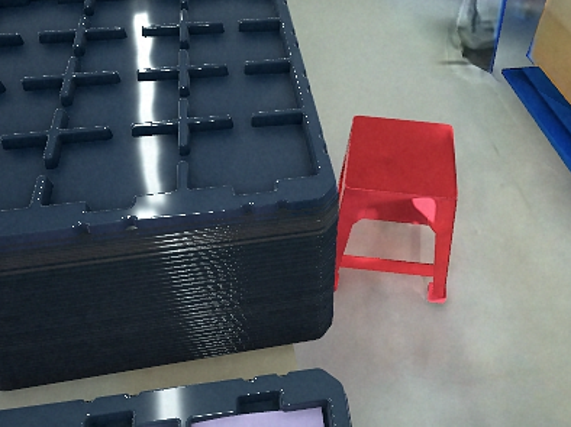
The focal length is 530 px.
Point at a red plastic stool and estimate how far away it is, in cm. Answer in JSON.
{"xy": [415, 165], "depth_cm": 130.5}
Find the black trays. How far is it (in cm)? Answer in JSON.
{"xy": [310, 317], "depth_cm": 52.9}
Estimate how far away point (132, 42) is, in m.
0.563
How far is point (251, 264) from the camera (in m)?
0.445
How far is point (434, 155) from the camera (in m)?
1.333
